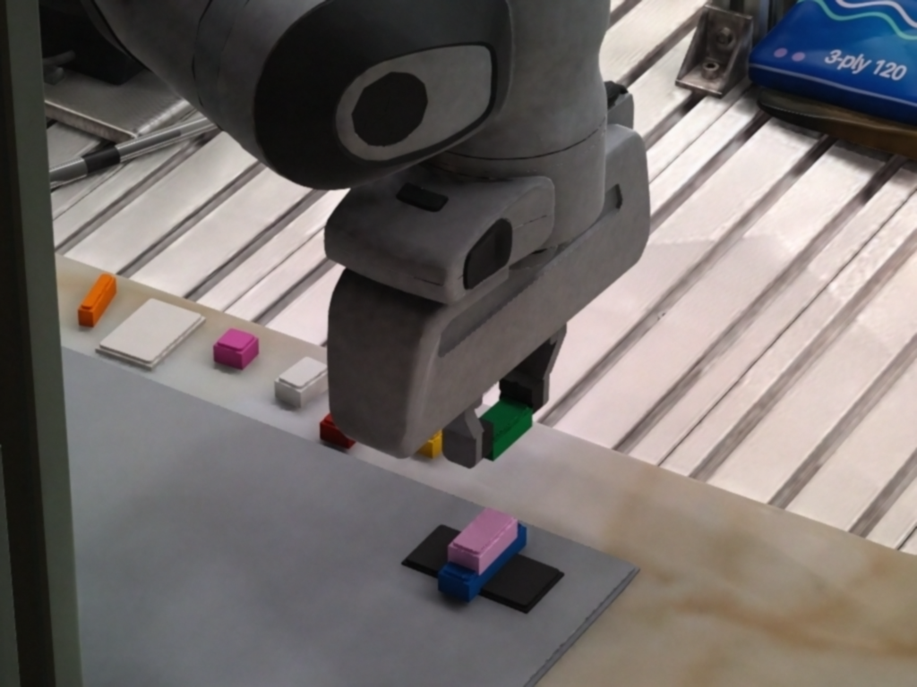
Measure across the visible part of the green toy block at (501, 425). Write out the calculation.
Real size ≈ 1.9 cm
Opposite edges: (487, 410), (515, 441)
Size in pixels = √((515 - 487)² + (441 - 410)²) = 42 px
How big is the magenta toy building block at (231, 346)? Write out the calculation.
Real size ≈ 2.2 cm
Opposite edges: (216, 342), (257, 355)
Size in pixels = √((257 - 216)² + (355 - 342)²) = 43 px
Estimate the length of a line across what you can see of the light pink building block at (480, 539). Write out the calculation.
Real size ≈ 1.8 cm
Opposite edges: (467, 526), (497, 556)
Size in pixels = √((497 - 467)² + (556 - 526)²) = 42 px
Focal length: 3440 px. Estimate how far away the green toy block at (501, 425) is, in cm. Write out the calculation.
Distance from the camera = focal length · real size / size in pixels = 3440 · 1.9 / 42 = 155.6 cm
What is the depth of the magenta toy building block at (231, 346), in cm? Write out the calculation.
Distance from the camera = focal length · real size / size in pixels = 3440 · 2.2 / 43 = 176.0 cm
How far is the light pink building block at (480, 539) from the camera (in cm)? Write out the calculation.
Distance from the camera = focal length · real size / size in pixels = 3440 · 1.8 / 42 = 147.4 cm
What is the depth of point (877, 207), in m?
1.750
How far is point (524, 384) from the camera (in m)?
1.517
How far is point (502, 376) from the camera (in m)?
1.466
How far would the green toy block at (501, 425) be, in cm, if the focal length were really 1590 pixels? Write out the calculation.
Distance from the camera = focal length · real size / size in pixels = 1590 · 1.9 / 42 = 71.9 cm
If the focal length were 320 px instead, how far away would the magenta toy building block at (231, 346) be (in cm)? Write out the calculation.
Distance from the camera = focal length · real size / size in pixels = 320 · 2.2 / 43 = 16.4 cm
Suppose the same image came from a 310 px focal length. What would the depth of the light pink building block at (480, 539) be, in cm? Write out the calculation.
Distance from the camera = focal length · real size / size in pixels = 310 · 1.8 / 42 = 13.3 cm
